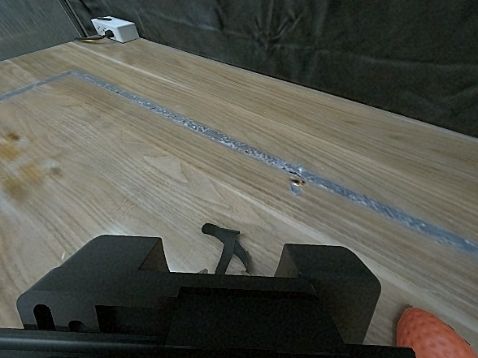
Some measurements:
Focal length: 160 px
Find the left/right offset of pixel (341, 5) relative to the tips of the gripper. Estimate: 19.9 centimeters right.
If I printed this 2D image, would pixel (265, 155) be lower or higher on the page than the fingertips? In the 2D image, pixel (265, 155) appears higher than the fingertips.
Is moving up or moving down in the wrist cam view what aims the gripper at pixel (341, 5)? Go up to aim at pixel (341, 5).
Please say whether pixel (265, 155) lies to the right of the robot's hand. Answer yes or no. Yes
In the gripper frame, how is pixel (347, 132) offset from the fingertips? Go 22.9 centimeters right, 10.2 centimeters up and 20.6 centimeters forward.
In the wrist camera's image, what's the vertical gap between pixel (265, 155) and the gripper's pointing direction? Target offset 6.8 centimeters up.
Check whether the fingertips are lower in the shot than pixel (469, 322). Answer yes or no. No.
